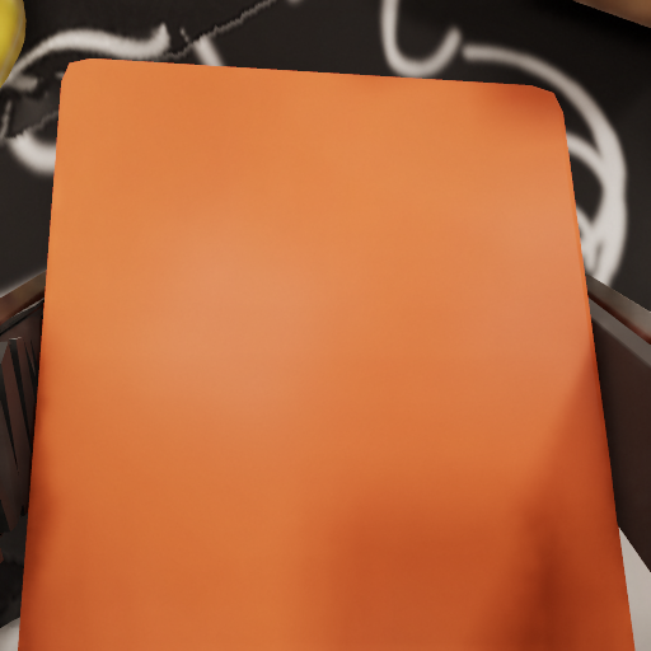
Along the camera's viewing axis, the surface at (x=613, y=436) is 6.3 centimetres out.
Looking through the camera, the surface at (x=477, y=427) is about 6.4 centimetres away.
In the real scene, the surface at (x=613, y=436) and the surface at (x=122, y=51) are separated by 14.9 centimetres, point to point.
